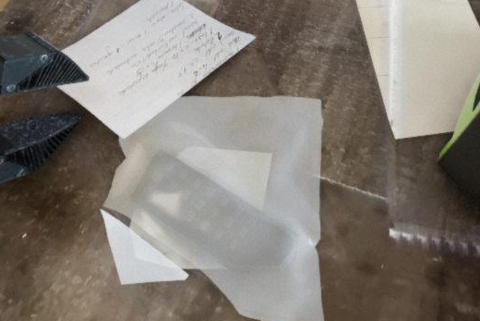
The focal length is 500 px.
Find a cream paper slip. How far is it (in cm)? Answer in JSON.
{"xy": [433, 45], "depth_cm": 41.3}
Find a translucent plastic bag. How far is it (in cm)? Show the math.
Position in the image: (249, 240)
Opposite edges: (102, 216), (319, 216)
Size in the image = 319 − 102 = 217 px
Actual size ≈ 14.3 cm
Depth = focal length × actual size / size in the image = 500 × 14.3 / 217 = 32.9 cm
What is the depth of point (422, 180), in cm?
34.8
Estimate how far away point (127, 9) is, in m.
0.43
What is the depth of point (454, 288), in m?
0.31
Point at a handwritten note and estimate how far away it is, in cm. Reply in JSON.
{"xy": [197, 43], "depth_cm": 41.3}
